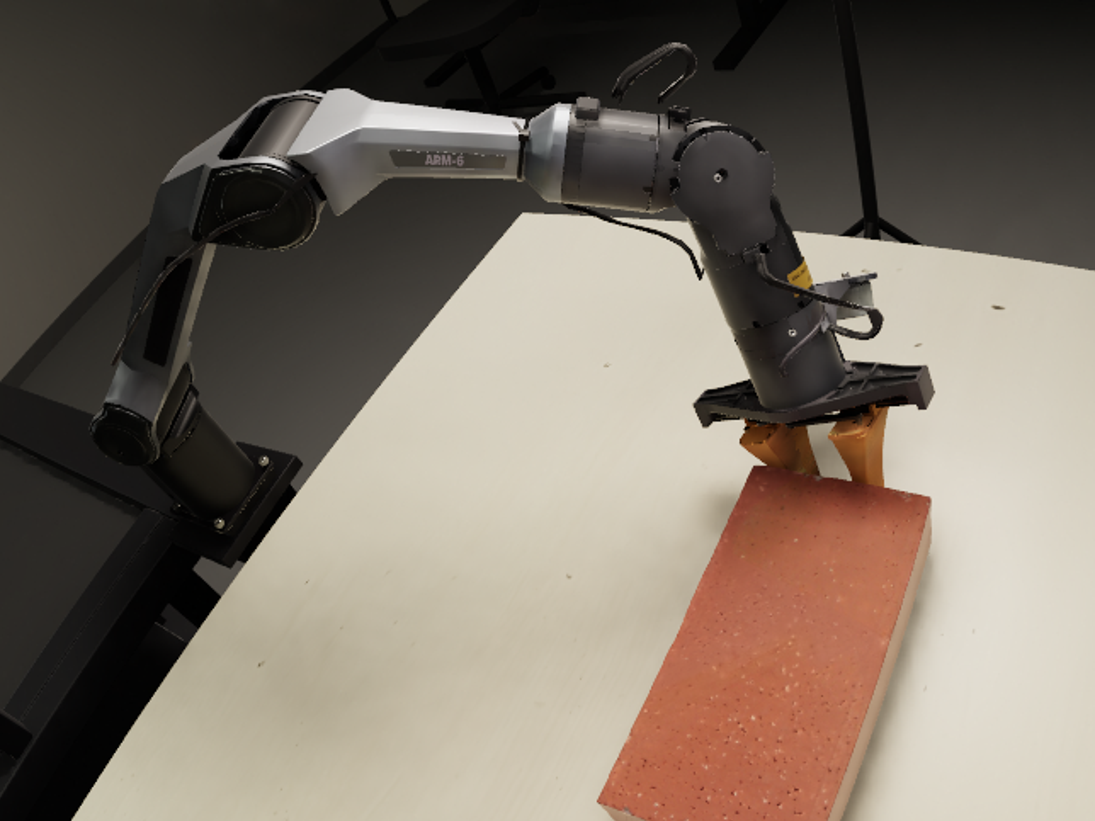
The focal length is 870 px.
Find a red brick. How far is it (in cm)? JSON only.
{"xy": [796, 667], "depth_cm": 45.4}
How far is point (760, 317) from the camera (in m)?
0.48
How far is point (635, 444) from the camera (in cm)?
66.6
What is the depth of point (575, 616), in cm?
58.1
